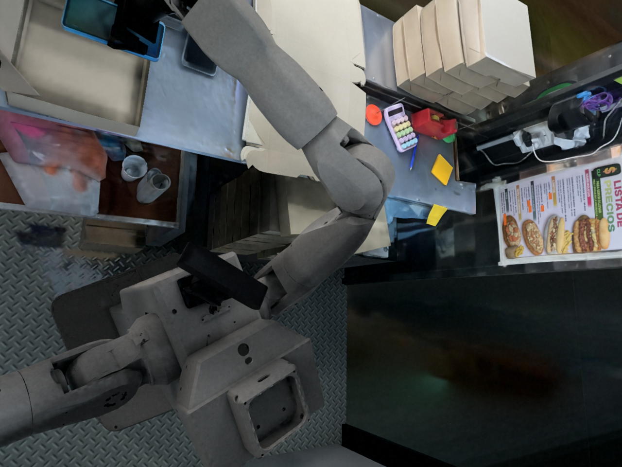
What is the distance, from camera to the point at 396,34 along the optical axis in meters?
1.362

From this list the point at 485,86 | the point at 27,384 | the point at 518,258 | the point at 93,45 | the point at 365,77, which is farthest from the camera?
the point at 518,258

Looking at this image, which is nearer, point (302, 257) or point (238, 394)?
point (238, 394)

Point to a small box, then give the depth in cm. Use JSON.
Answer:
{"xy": [459, 86], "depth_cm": 128.7}

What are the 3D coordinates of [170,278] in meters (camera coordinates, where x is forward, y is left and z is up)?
(0.813, 0.275, -0.089)

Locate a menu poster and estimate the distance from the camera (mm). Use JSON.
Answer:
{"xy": [583, 227], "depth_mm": 1365}

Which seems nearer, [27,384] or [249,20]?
[249,20]

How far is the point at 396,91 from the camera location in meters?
1.350

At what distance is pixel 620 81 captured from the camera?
1.221 meters

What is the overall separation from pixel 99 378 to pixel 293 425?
372 mm

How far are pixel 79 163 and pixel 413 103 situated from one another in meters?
1.062

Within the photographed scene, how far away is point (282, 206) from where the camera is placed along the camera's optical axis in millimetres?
1201

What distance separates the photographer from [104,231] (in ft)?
5.205

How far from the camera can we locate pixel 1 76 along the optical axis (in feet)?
2.280

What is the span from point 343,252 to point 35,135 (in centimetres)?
94.1

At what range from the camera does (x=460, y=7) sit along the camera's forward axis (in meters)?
1.176

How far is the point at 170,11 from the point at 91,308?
3.822ft

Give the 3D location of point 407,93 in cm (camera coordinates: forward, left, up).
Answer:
(138.1, -32.1, 46.5)

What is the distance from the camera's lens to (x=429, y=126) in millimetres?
1389
